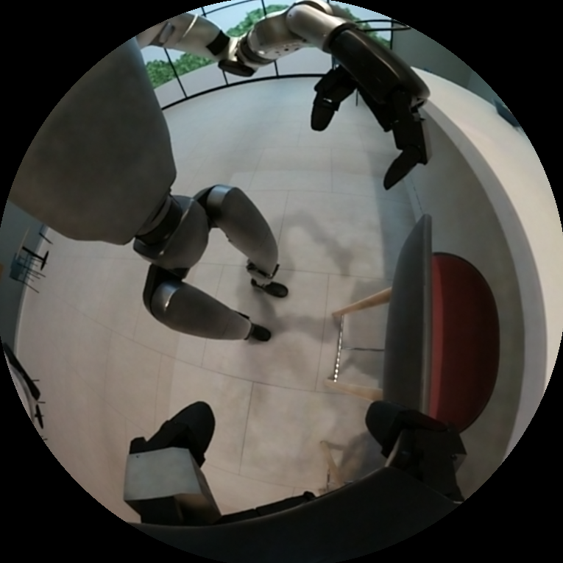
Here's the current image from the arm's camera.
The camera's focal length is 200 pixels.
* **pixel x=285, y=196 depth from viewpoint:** 1.246 meters
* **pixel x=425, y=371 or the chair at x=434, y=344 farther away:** the chair at x=434, y=344
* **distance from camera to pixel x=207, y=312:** 0.364 meters
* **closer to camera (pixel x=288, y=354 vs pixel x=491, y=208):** pixel x=491, y=208
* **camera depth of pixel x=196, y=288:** 0.352 meters
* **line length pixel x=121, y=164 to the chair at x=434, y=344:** 0.545 meters
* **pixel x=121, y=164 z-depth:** 0.127 meters
